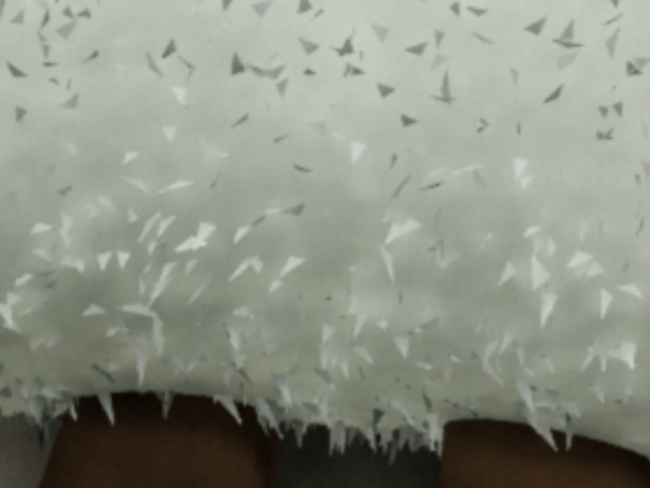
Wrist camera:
In this image, the depth of pixel (145, 12) is roughly 0.080 metres.
The real-world distance between pixel (488, 482) and pixel (63, 263) is approximately 0.025 metres.
Measured from the camera, pixel (502, 56) is 0.078 metres away.
The depth of pixel (63, 263) is 0.082 metres.
Pixel (395, 31) appears at a camera distance of 0.079 metres.
Pixel (66, 333) has a depth from the camera of 0.086 metres.
Relative to the camera, pixel (251, 263) sits at a depth of 0.082 metres.
